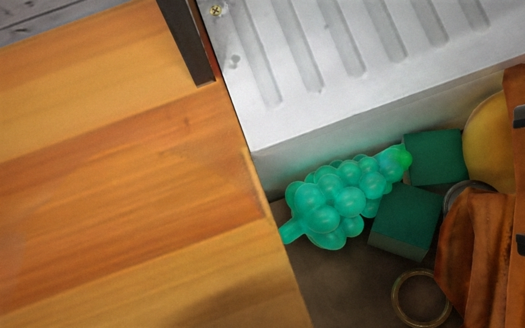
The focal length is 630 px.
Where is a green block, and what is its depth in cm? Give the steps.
Pixel: (410, 211)
Endpoints: (377, 211), (434, 230)
Size in the image = sqrt((434 - 377)^2 + (230 - 211)^2) = 60 px
Actual size: about 2.9 cm
Depth = focal length * actual size / size in the image = 630 * 2.9 / 60 = 30.4 cm
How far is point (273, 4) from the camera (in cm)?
27.2
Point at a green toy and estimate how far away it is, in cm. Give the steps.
Pixel: (337, 202)
Endpoints: (328, 165), (363, 227)
Size in the image = sqrt((363 - 328)^2 + (227 - 165)^2) = 71 px
Actual size: about 3.6 cm
Depth = focal length * actual size / size in the image = 630 * 3.6 / 71 = 31.9 cm
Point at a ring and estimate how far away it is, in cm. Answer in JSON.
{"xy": [397, 305], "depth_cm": 32.2}
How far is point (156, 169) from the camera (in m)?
0.257
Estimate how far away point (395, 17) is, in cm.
26.5
